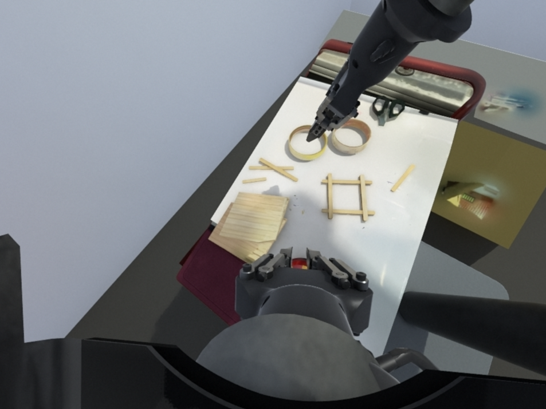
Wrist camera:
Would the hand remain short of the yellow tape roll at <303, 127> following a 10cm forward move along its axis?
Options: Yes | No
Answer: Yes
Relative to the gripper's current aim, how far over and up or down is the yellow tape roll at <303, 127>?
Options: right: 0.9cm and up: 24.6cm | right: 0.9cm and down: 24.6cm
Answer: right: 0.9cm and up: 24.6cm
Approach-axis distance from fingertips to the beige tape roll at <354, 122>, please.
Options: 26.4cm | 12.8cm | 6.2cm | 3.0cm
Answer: 26.4cm
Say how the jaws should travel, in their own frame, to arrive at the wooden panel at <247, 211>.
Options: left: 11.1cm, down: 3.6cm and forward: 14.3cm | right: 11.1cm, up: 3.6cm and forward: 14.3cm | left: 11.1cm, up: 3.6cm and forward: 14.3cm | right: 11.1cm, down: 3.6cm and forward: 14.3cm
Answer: left: 11.1cm, up: 3.6cm and forward: 14.3cm
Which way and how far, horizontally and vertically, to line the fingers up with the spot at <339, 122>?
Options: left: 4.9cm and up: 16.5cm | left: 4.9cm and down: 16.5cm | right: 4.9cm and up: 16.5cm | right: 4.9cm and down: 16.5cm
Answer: right: 4.9cm and up: 16.5cm
